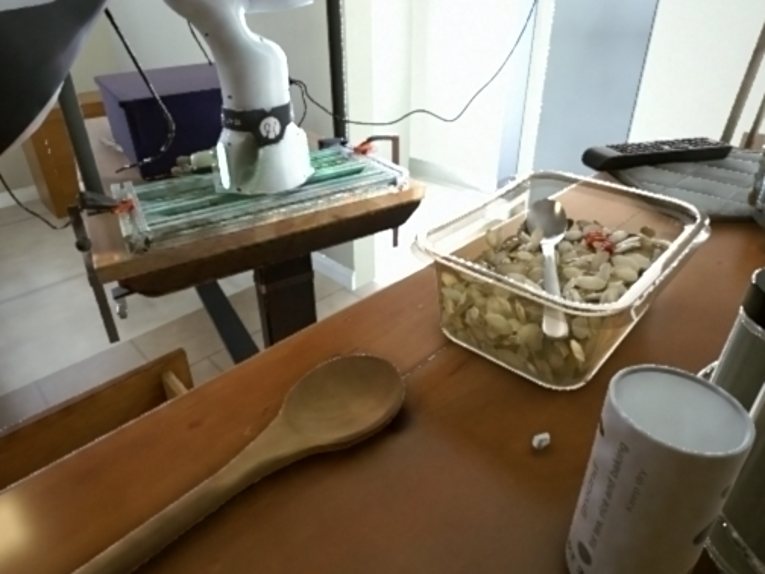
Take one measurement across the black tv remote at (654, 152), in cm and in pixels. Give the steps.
Actual size ≈ 17.6 cm
Edges: (581, 160), (732, 145)
Apparent size = √((732 - 581)² + (160 - 145)²) = 152 px
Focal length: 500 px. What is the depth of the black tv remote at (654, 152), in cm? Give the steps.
Distance = focal length × actual size / apparent size = 500 × 17.6 / 152 = 57.9 cm
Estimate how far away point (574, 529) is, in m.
0.194
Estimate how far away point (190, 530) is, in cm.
22.3
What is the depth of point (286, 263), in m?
0.916
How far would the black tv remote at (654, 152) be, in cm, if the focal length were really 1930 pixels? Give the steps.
Distance = focal length × actual size / apparent size = 1930 × 17.6 / 152 = 223.5 cm
